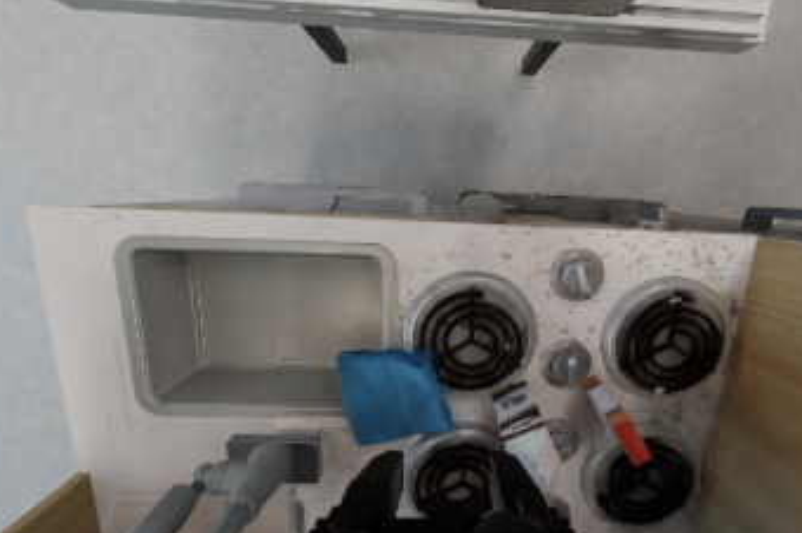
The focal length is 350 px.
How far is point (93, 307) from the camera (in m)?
0.336
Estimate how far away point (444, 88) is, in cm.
87.0
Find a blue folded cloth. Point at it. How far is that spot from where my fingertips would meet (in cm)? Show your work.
Where the fingertips would meet: pixel (446, 474), depth ≈ 17.8 cm
Blue folded cloth: pixel (378, 404), depth ≈ 35.7 cm
Ahead = object depth - fingertip depth = 35.7 - 17.8 = 17.9 cm
Right of the fingertips ≈ -7.3 cm
Down from the fingertips ≈ 3.7 cm
Total distance = √(ahead² + right² + down²) = √(17.9² + (-7.3)² + 3.7²) = 19.7 cm
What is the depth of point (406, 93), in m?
0.869
